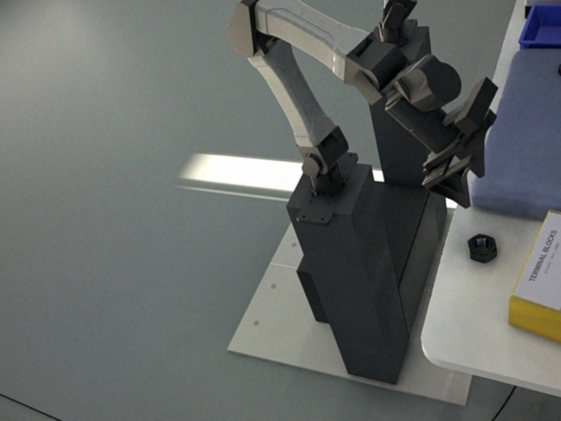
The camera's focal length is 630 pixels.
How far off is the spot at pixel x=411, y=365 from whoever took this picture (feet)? Approx. 5.7 feet.
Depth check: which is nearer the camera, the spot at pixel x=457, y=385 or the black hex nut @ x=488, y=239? The black hex nut @ x=488, y=239.
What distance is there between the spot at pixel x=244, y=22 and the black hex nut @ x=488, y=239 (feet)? Approx. 1.8 feet.
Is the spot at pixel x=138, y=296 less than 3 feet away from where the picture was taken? No.
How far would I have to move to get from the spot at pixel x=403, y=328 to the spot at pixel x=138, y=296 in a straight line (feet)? Approx. 3.1 feet.
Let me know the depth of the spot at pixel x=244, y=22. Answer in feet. Approx. 3.3 feet.
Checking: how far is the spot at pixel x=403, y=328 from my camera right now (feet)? Approx. 5.6 feet.
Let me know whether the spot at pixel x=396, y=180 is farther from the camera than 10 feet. No.
